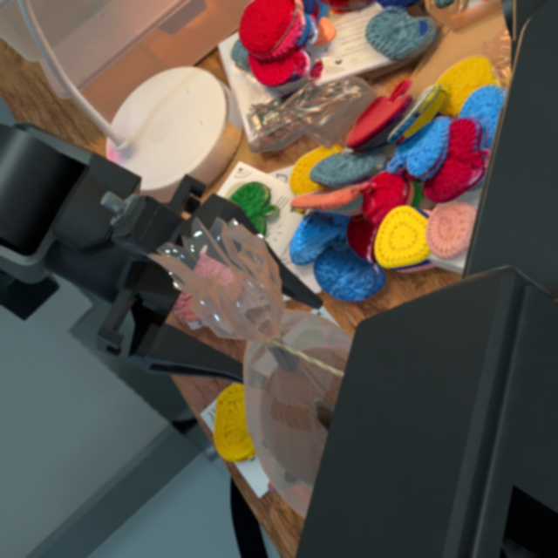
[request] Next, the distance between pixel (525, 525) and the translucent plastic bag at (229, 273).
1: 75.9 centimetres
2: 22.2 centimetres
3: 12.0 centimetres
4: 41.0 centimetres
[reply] 2
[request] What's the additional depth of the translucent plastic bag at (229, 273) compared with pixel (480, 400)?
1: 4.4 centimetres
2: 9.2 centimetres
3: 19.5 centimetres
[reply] 3
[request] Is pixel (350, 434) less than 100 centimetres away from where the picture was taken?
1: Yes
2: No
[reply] 1
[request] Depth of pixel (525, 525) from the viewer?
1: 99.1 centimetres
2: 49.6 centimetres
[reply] 2
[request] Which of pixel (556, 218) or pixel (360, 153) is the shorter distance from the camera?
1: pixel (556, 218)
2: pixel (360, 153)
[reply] 1
